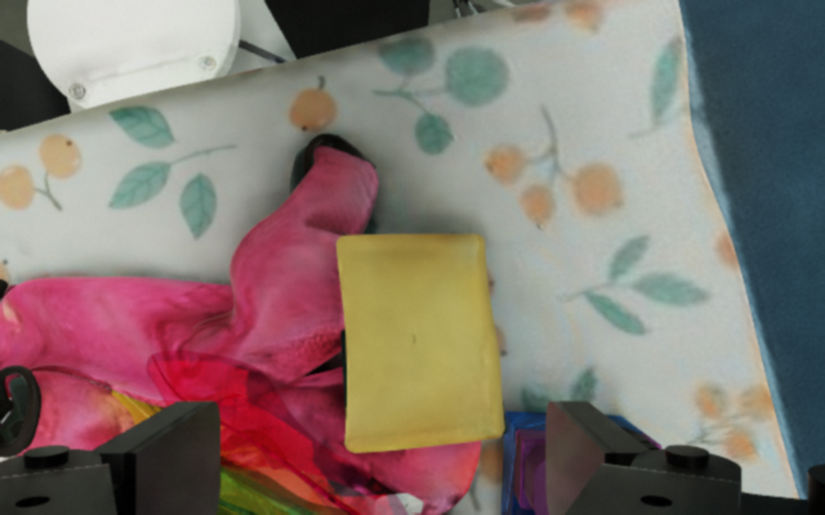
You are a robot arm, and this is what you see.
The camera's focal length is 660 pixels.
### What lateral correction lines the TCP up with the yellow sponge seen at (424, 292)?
Right: 1.1 cm

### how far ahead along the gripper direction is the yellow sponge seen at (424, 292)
18.0 cm

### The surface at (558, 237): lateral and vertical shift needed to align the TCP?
Right: 8.4 cm, up: 4.9 cm

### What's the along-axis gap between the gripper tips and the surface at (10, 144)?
23.1 cm

